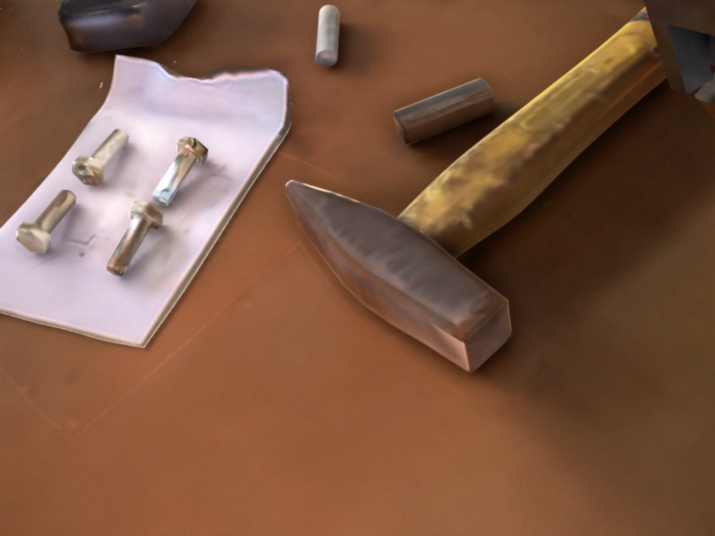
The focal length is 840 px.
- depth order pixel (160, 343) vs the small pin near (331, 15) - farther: small pin near (331, 15)
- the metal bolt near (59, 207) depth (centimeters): 36.3
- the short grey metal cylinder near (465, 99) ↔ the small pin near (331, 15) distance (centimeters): 10.3
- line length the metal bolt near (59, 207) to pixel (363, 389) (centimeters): 16.7
